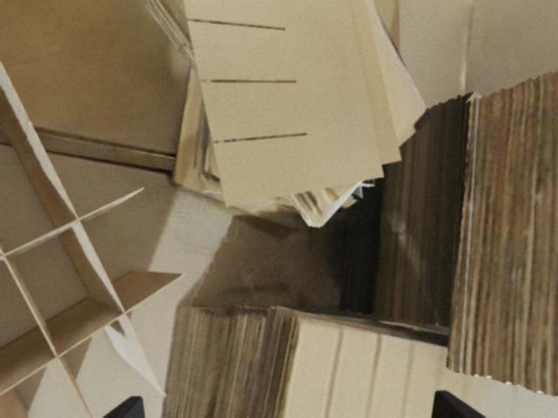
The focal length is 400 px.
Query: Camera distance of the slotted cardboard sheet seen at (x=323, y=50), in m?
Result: 0.412 m
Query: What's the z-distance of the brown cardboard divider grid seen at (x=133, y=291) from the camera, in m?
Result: 0.371 m
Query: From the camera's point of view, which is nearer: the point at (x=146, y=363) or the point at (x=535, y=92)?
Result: the point at (x=146, y=363)
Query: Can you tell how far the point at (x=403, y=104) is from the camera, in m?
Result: 0.477 m
